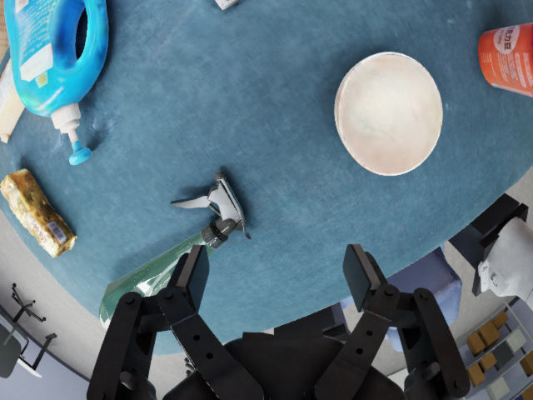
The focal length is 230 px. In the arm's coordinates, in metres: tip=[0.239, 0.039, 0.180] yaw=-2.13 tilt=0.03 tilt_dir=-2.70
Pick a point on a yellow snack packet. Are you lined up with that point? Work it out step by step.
Yellow snack packet: pixel (21, 189)
Spot straight below the gripper: (269, 176)
Gap right in the picture ≈ -0.381 m
Gap up in the picture ≈ 0.013 m (as if seen from straight overhead; perspective puts the point's pixel below the landing spot)
Picture right, in the arm's axes = (cos(yaw), sin(yaw)) = (cos(-2.13), sin(-2.13)) = (-0.531, -0.848)
Picture up, in the arm's axes = (-sin(yaw), cos(yaw)) = (0.848, -0.531)
Move = gap right × picture right + gap up × picture up = -0.381 × (-0.531, -0.848) + 0.013 × (0.848, -0.531) = (0.213, 0.316) m
New position = tip + move = (0.239, 0.039) + (0.213, 0.316) = (0.452, 0.355) m
Length of the move = √(0.213² + 0.316²) = 0.381 m
Lined up (within 0.02 m)? 0.381 ≥ 0.02, so no
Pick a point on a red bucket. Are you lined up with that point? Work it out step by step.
Red bucket: pixel (494, 67)
Spot straight below the gripper: (269, 176)
Gap right in the picture ≈ 0.300 m
Gap up in the picture ≈ 0.177 m
Picture right, in the arm's axes = (cos(yaw), sin(yaw)) = (cos(-2.13), sin(-2.13)) = (-0.531, -0.848)
Picture up, in the arm's axes = (-sin(yaw), cos(yaw)) = (0.848, -0.531)
Move = gap right × picture right + gap up × picture up = 0.300 × (-0.531, -0.848) + 0.177 × (0.848, -0.531) = (-0.009, -0.348) m
New position = tip + move = (0.239, 0.039) + (-0.009, -0.348) = (0.230, -0.309) m
Length of the move = √((-0.009)² + (-0.348)²) = 0.348 m
Lined up (within 0.02 m)? 0.348 ≥ 0.02, so no
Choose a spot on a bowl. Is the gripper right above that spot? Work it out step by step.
Bowl: pixel (392, 91)
Spot straight below the gripper: (269, 176)
Gap right in the picture ≈ 0.135 m
Gap up in the picture ≈ 0.106 m
Picture right, in the arm's axes = (cos(yaw), sin(yaw)) = (cos(-2.13), sin(-2.13)) = (-0.531, -0.848)
Picture up, in the arm's axes = (-sin(yaw), cos(yaw)) = (0.848, -0.531)
Move = gap right × picture right + gap up × picture up = 0.135 × (-0.531, -0.848) + 0.106 × (0.848, -0.531) = (0.018, -0.171) m
New position = tip + move = (0.239, 0.039) + (0.018, -0.171) = (0.257, -0.132) m
Length of the move = √(0.018² + (-0.171)²) = 0.172 m
Lined up (within 0.02 m)? 0.172 ≥ 0.02, so no
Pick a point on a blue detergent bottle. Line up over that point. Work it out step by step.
Blue detergent bottle: pixel (47, 91)
Spot straight below the gripper: (269, 176)
Gap right in the picture ≈ -0.229 m
Gap up in the picture ≈ 0.129 m
Picture right, in the arm's axes = (cos(yaw), sin(yaw)) = (cos(-2.13), sin(-2.13)) = (-0.531, -0.848)
Picture up, in the arm's axes = (-sin(yaw), cos(yaw)) = (0.848, -0.531)
Move = gap right × picture right + gap up × picture up = -0.229 × (-0.531, -0.848) + 0.129 × (0.848, -0.531) = (0.231, 0.126) m
New position = tip + move = (0.239, 0.039) + (0.231, 0.126) = (0.470, 0.165) m
Length of the move = √(0.231² + 0.126²) = 0.263 m
Lined up already (within 0.02 m)? 0.263 ≥ 0.02, so no
